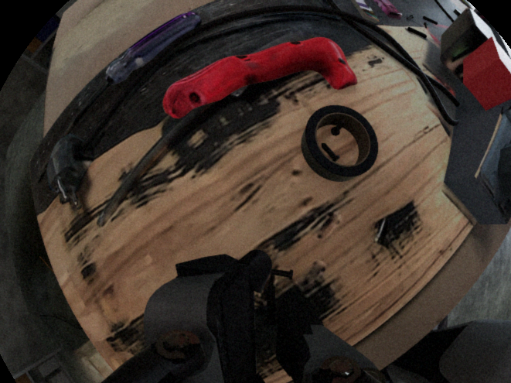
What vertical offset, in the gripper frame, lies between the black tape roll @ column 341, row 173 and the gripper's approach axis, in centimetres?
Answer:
up by 6.2
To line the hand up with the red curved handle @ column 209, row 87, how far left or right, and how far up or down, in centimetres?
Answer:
left by 4.1; up by 12.3
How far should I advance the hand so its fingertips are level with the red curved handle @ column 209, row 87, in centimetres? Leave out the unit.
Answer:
4.7
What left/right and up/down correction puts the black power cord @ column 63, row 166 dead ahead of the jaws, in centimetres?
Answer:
left by 16.6; up by 8.0
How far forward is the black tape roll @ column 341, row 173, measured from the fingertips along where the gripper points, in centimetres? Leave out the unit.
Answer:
3.3
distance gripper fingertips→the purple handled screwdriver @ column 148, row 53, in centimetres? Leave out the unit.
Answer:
21.2
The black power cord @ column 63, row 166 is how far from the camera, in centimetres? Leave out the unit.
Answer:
10.2
